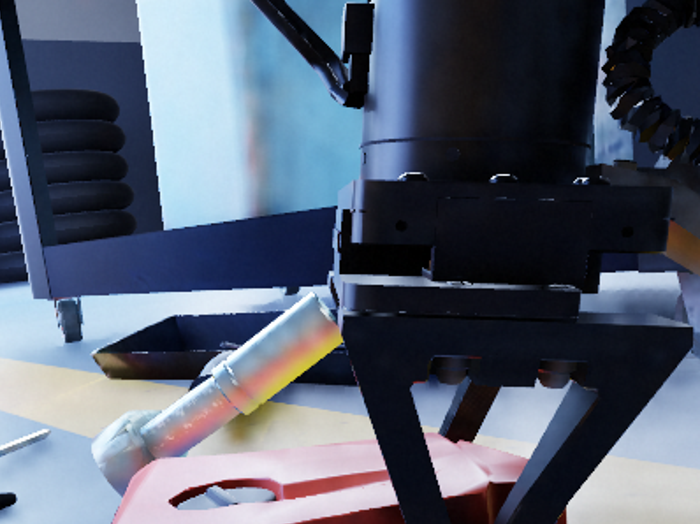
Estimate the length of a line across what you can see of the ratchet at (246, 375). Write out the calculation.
Physical size ≈ 10.1 cm
Endpoints: (100, 471), (334, 318)
Size in the image = √((334 − 100)² + (471 − 318)²) = 280 px
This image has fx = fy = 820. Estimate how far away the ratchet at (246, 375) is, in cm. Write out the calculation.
Depth = focal length × physical size ÷ size in the image = 820 × 10.1 ÷ 280 = 29.6 cm
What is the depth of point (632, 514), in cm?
25.5
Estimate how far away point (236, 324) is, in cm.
65.4
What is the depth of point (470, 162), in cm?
18.7
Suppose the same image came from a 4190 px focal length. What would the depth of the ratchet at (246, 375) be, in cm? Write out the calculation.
Depth = focal length × physical size ÷ size in the image = 4190 × 10.1 ÷ 280 = 151.1 cm
